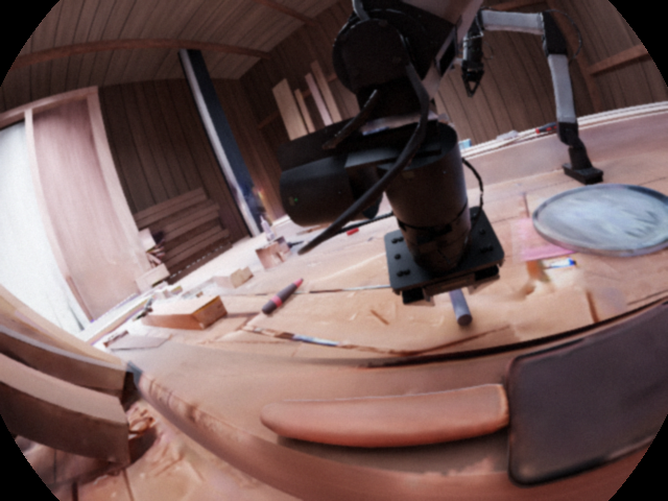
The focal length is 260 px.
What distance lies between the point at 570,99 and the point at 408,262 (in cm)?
72.7

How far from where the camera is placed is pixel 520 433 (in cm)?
7.3

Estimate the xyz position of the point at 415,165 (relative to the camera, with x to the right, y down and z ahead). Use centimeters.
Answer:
(4.4, -4.5, 12.7)

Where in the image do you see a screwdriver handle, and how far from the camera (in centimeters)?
(270,308), 55.6 centimeters

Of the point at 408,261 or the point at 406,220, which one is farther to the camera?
the point at 408,261

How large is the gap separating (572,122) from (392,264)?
0.717m

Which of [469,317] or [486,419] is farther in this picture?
[469,317]

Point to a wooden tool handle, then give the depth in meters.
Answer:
[308, 423], 0.122 meters

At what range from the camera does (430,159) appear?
125 mm

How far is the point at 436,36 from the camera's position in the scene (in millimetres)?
90

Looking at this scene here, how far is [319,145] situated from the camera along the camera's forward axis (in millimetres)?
164

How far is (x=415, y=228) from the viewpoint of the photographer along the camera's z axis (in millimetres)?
167

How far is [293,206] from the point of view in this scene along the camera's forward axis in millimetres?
183

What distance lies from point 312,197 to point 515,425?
0.180 metres

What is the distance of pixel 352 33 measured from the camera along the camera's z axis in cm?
9.6

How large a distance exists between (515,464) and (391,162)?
6.53 inches

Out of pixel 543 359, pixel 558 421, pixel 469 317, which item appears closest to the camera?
pixel 558 421

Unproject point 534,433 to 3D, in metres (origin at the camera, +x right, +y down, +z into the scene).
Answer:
(0.090, 0.082, 0.068)

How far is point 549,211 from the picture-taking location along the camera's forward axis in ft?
1.347
